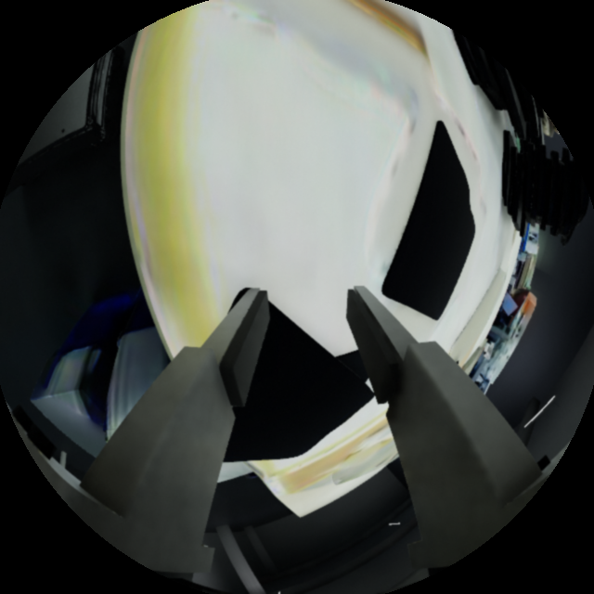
> which is nearer, the spot at pixel (435, 167) or the spot at pixel (468, 460)
spot at pixel (468, 460)
> Going by depth from the camera, is the spot at pixel (462, 253) the nearer one relative to the spot at pixel (324, 359)? Yes or no?
No.
> The spot at pixel (468, 460) is how far from the spot at pixel (471, 233) in inches? No need to be exact. Leave out the unit.
9
> Along the viewing direction, how far away is the spot at pixel (284, 334) in inches? No need to be exact. Leave out the unit.
4
